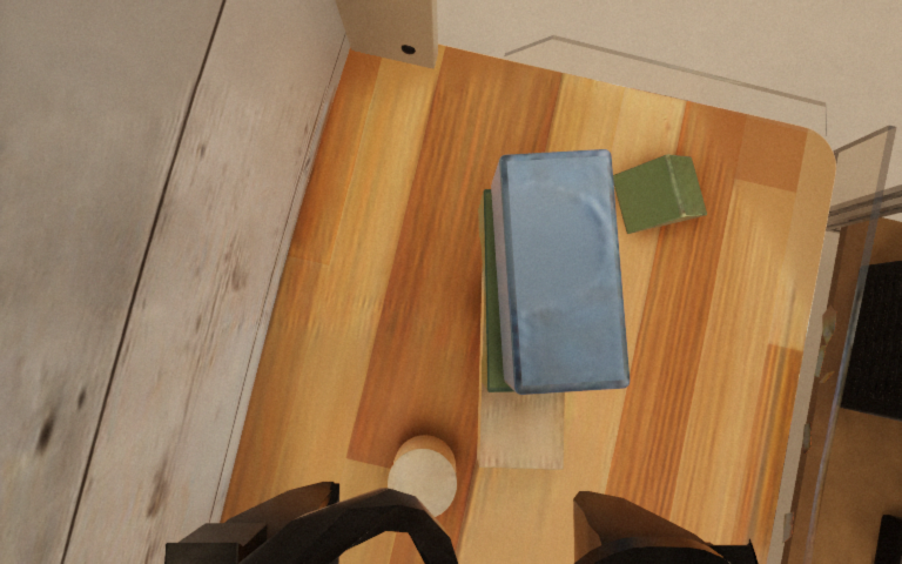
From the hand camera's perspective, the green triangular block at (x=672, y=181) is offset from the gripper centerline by 4.3 inches up.
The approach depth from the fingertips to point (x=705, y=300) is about 5.4 inches.
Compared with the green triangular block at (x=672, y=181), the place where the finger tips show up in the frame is lower.
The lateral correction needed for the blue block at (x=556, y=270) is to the right.
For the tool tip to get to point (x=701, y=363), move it 4.6 inches right, 1.1 inches up and 5.5 inches forward.
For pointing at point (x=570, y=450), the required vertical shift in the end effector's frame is down.
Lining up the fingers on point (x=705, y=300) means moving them 4.7 inches right and 2.3 inches up.
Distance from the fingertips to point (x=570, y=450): 5.9 inches.
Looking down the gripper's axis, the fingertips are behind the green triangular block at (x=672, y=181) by 4.6 inches.
